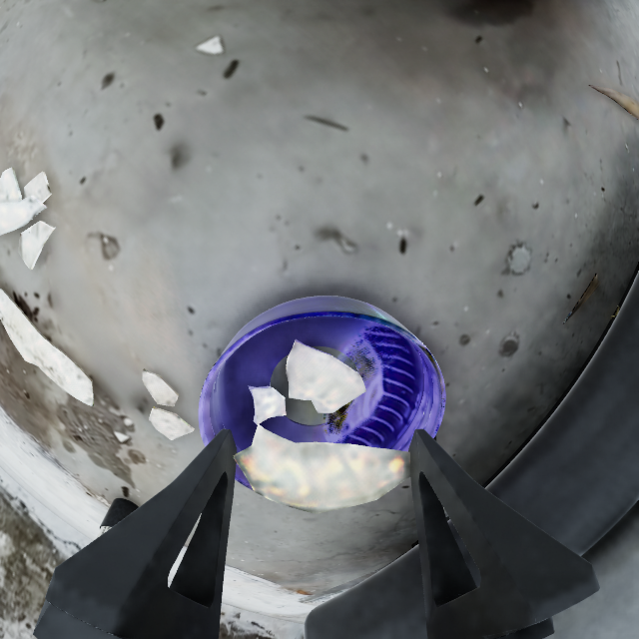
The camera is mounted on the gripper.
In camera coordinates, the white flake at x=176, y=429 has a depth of 158mm.
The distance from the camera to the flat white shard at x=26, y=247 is 115mm.
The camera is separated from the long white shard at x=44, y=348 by 134mm.
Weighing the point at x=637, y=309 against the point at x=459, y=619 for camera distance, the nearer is the point at x=459, y=619.
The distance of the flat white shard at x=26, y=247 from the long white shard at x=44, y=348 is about 60mm.
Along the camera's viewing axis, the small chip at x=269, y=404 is 144mm out.
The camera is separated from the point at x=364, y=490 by 101mm.
